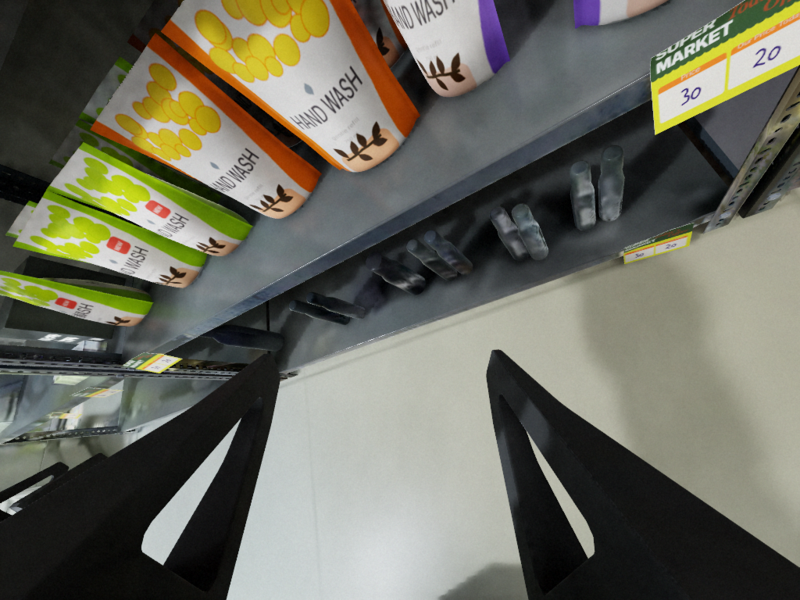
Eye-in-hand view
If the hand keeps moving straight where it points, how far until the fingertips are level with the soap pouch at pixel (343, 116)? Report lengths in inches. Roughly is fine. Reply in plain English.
Along the gripper's pointing direction, the soap pouch at pixel (343, 116) lies ahead of the fingertips by 12in.
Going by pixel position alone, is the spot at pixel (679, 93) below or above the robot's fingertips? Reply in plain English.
In the shot, the spot at pixel (679, 93) is above the robot's fingertips.
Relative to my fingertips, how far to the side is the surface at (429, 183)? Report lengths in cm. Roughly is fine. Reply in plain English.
The horizontal offset in the image from the tool tip to the surface at (429, 183) is 4cm to the right.
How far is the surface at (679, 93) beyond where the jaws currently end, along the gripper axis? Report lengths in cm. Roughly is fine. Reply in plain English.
In the gripper's forward direction, the gap from the tips to the surface at (679, 93) measures 24cm.
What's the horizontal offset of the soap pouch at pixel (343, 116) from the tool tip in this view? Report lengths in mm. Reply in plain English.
The off-center distance of the soap pouch at pixel (343, 116) from the gripper centerline is 53mm to the left.
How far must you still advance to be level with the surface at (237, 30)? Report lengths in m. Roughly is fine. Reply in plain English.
The axial distance from the jaws to the surface at (237, 30) is 0.28m.
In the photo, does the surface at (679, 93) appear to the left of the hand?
No.
